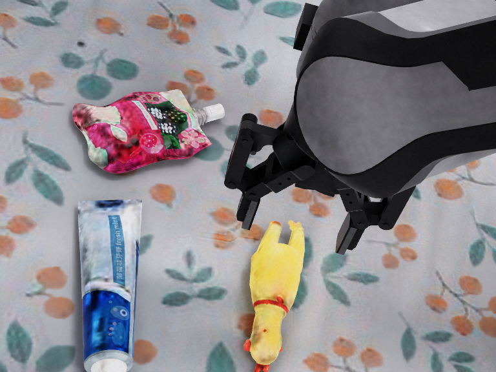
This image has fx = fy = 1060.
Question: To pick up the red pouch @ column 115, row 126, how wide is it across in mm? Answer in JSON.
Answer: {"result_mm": 122}

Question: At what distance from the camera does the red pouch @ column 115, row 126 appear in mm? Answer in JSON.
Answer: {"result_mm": 986}

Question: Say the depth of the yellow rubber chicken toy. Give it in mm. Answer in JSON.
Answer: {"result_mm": 895}

